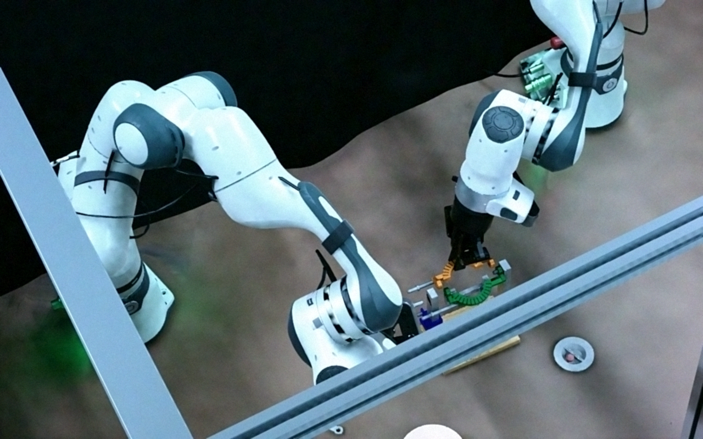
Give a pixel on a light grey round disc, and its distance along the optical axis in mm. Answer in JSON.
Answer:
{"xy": [577, 348], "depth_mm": 2623}

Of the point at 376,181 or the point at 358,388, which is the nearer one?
the point at 358,388

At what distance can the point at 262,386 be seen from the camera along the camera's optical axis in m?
2.620

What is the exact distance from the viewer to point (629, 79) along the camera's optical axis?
302.3cm

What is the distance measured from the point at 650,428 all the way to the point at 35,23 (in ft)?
4.221

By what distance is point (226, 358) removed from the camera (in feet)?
8.734

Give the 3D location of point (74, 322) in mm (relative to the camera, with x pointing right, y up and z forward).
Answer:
(-251, -94, 1274)

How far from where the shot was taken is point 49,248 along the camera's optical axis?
1326mm

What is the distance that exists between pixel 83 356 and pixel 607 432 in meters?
0.990

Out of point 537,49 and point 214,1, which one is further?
point 537,49

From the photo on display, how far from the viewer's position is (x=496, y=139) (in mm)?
2244

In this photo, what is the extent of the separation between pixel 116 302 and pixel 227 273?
4.911 feet

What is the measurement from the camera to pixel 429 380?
2607 millimetres

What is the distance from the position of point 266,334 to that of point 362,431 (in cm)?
28.2

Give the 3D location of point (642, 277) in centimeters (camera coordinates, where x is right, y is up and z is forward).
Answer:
(56.3, -11.2, 271.5)

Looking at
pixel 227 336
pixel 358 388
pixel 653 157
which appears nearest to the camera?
pixel 358 388

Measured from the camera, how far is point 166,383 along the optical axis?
2.637 m

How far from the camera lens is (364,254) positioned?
2.154 meters
